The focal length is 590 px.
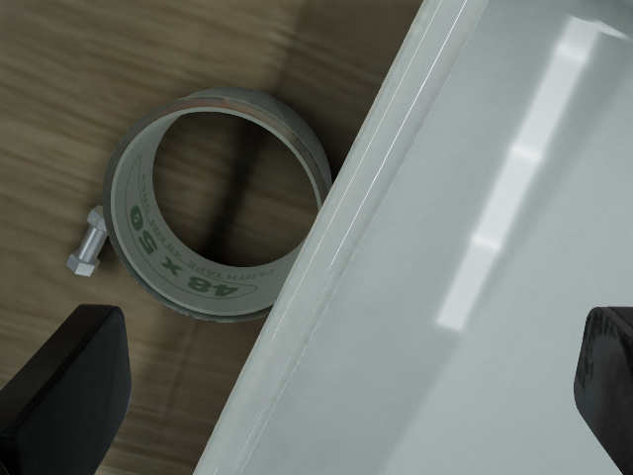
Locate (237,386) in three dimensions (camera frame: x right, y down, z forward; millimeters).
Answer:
(-25, 48, 188)

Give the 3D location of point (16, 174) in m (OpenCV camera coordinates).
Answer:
(-0.135, -0.028, 0.265)

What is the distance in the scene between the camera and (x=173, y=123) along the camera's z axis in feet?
0.84

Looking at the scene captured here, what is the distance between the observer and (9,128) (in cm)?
25.8

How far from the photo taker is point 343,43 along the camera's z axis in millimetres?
243

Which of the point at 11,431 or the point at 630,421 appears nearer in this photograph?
the point at 11,431

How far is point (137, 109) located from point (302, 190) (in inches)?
3.12

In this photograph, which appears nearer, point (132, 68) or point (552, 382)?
point (132, 68)

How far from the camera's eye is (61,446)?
0.08 m

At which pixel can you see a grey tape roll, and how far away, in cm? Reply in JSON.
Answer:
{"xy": [134, 199], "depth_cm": 23.9}

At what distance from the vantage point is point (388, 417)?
29.7cm

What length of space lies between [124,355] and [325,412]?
0.21 m

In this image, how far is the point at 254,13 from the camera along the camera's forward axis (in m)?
0.24

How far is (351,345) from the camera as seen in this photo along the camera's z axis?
285 mm

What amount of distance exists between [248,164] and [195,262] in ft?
0.17

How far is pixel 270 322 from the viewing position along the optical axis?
18.0 cm

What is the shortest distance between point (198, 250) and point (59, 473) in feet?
0.64
